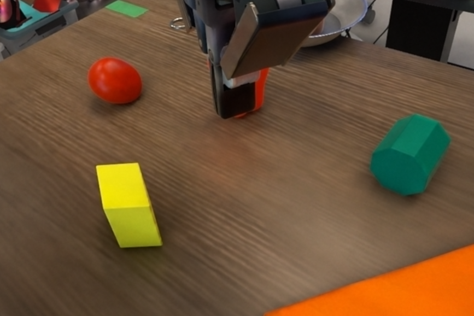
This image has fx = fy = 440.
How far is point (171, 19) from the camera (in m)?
0.525
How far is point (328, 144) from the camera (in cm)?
33.9
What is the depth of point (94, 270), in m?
0.277
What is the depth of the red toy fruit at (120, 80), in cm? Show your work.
Real size ~ 4.7 cm
Edges: (88, 80), (141, 80)
Size in the image = 141 - 88 = 53 px
Distance from the camera = focal length * real size / size in the image = 440 * 4.7 / 53 = 39.0 cm
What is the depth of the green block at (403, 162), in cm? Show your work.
Real size ~ 5.4 cm
Edges: (388, 188), (430, 119)
Size in the image = sqrt((430 - 388)**2 + (188 - 119)**2) = 81 px
Distance from the camera = focal length * real size / size in the image = 440 * 5.4 / 81 = 29.3 cm
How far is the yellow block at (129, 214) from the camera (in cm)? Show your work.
Real size ~ 5.5 cm
Edges: (115, 164), (138, 246)
Size in the image = sqrt((138 - 115)**2 + (246 - 164)**2) = 85 px
Distance from the camera = focal length * real size / size in the image = 440 * 5.5 / 85 = 28.5 cm
